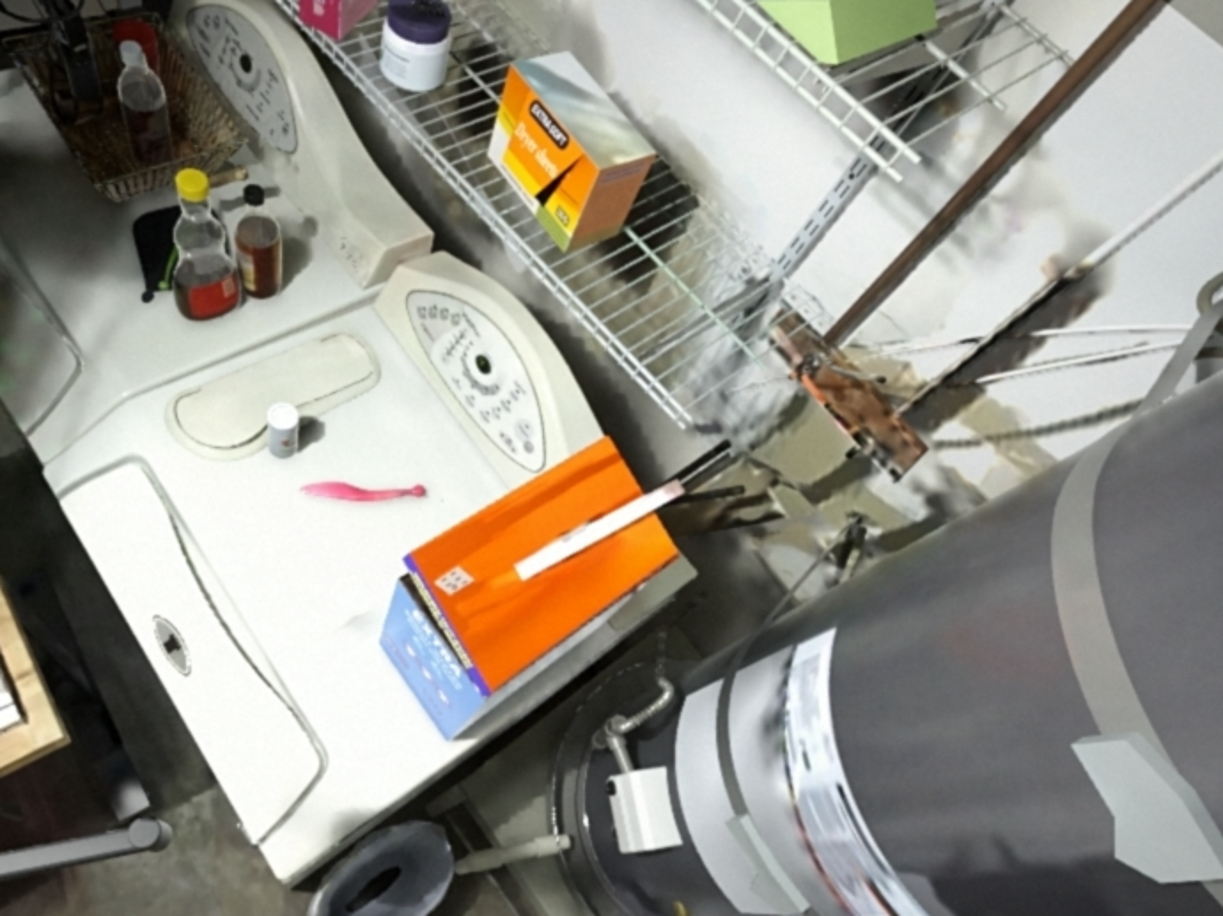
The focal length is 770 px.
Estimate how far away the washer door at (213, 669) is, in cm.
107.5
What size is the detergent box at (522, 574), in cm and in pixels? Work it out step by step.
Physical size ≈ 38.4 cm
Edges: (397, 671), (638, 487)
Apparent size = √((638 - 397)² + (671 - 487)²) = 303 px
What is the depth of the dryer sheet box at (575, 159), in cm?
91.4
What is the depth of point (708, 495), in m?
1.246
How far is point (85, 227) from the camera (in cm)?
121.4
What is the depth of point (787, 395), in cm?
120.7
